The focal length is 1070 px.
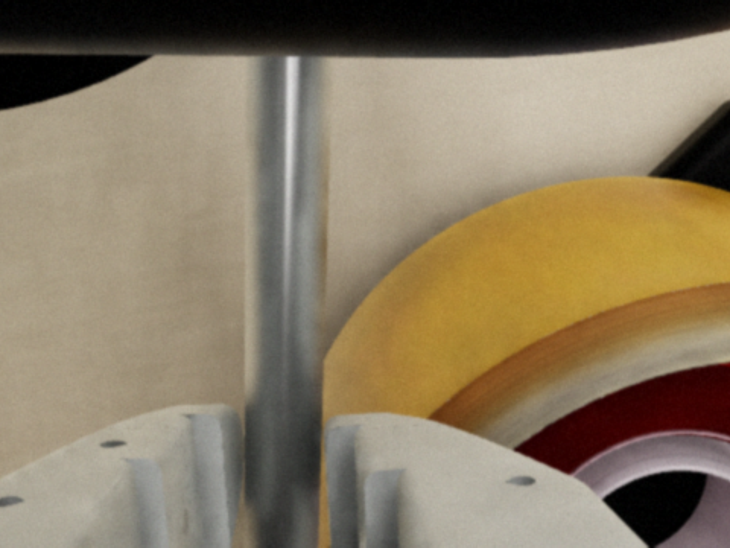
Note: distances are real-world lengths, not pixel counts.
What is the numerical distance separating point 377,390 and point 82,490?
5.5cm

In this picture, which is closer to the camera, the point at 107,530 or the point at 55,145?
the point at 107,530

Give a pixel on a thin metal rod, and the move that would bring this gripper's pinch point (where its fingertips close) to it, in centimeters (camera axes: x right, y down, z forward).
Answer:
(297, 89), offset (-0.8, -2.6, -1.3)

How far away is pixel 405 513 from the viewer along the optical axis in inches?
2.40

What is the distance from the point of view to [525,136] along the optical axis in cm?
14.9

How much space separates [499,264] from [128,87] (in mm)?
59

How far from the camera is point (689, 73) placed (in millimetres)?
147

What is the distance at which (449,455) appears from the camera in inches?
2.64

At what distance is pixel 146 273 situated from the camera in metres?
0.153

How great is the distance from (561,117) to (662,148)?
0.050 feet

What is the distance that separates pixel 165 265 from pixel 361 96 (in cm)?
3.7

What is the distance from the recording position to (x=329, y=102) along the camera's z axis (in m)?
0.076

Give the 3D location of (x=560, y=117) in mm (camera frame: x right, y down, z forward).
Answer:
(27, -22, 149)

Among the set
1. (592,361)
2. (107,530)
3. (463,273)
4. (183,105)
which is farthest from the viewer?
(183,105)

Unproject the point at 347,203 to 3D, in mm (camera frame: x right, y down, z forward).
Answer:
(-2, -10, 151)

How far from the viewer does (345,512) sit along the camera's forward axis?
7.7 centimetres

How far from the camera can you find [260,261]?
7.8cm
